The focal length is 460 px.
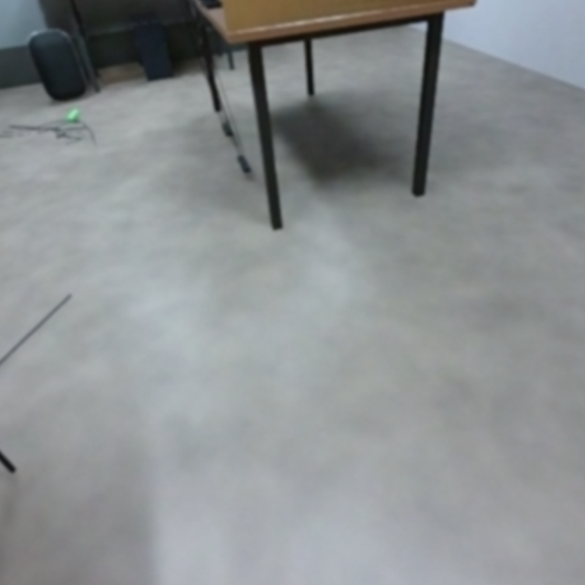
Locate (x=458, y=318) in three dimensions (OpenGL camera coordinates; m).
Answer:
(0.529, -0.083, -1.449)

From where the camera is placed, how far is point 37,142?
9.520 feet

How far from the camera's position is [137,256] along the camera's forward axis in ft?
6.10

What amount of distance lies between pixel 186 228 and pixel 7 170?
1.37m

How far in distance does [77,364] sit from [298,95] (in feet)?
8.05

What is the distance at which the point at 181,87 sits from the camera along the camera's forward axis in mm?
3530

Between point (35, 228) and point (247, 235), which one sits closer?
point (247, 235)

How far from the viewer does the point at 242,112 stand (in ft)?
9.86

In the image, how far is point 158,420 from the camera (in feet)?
4.15

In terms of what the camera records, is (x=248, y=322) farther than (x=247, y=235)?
No

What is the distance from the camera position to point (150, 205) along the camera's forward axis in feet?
7.12

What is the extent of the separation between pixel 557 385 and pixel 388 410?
468 millimetres

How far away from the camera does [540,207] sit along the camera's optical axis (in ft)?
6.16

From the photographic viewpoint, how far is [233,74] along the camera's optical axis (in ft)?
12.07

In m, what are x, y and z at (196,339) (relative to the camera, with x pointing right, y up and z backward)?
(-0.306, -0.150, -1.482)

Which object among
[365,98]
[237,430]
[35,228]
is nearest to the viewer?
[237,430]

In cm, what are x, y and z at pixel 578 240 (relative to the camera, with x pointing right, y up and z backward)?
(107.9, 19.7, -169.4)

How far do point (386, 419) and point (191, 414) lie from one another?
528mm

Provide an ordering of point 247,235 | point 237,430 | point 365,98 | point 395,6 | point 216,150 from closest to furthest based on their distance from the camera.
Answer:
1. point 237,430
2. point 395,6
3. point 247,235
4. point 216,150
5. point 365,98

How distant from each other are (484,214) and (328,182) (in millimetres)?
732

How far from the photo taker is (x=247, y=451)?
1171 millimetres

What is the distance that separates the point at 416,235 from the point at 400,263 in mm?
194

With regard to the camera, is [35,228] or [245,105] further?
[245,105]
